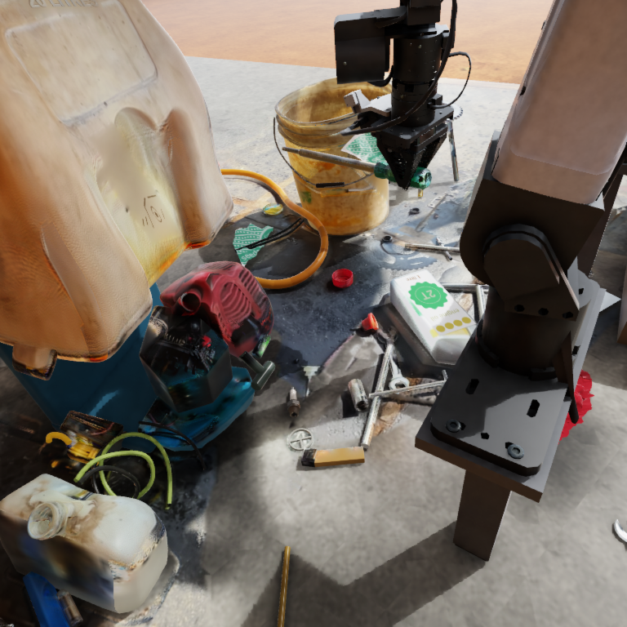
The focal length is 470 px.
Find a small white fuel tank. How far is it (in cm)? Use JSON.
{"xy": [123, 542], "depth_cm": 48.4}
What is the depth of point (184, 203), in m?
0.641
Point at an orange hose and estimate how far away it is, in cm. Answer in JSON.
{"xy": [275, 186], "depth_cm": 130.1}
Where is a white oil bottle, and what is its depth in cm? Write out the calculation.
Position in the image: (428, 324)
Edges: (413, 331), (452, 297)
Apparent size = √((452 − 413)² + (331 − 297)²) = 52 px
True size ≈ 8.8 cm
Depth = focal length × true size ÷ apparent size = 470 × 8.8 ÷ 52 = 79.5 cm
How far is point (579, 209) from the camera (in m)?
0.242
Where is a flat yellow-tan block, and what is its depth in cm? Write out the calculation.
Position in the image: (349, 455)
Edges: (302, 457), (364, 456)
Apparent size = √((364 − 302)² + (457 − 456)²) = 62 px
True size ≈ 8.6 cm
Depth = focal length × true size ÷ apparent size = 470 × 8.6 ÷ 62 = 65.2 cm
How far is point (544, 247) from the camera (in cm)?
25.1
